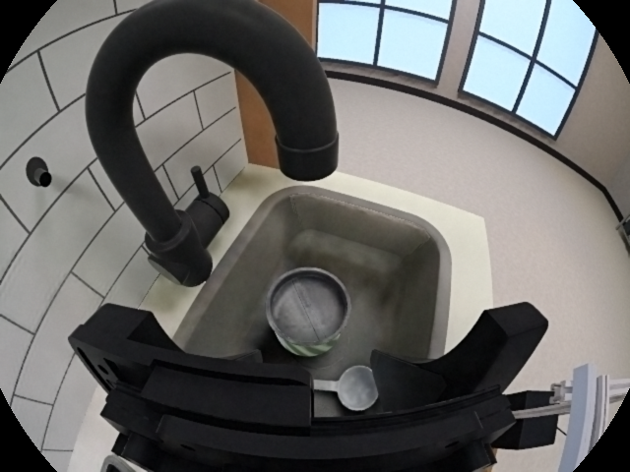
Input: Give me the depth of point column 420, row 265. In metres, please.
Output: Approximately 0.217 m.
Input: Give me the depth of the tap lever at column 214, row 201. In metres, please.
Output: Approximately 0.168 m.
Input: Give me the depth of the green striped can at column 298, row 323. In metres, please.
Output: Approximately 0.177 m.
Input: Give me the depth of the spoon at column 360, row 379. In metres, please.
Output: Approximately 0.186 m.
Input: Give me the depth of point column 207, row 91. In metres, please.
Output: Approximately 0.159 m.
Input: Give me the depth of point column 393, row 406. In metres, please.
Output: Approximately 0.096 m.
Input: What's the 3D distance the spoon at column 360, row 379 to point column 407, row 270? In metres, please.
Output: Best guess: 0.122 m.
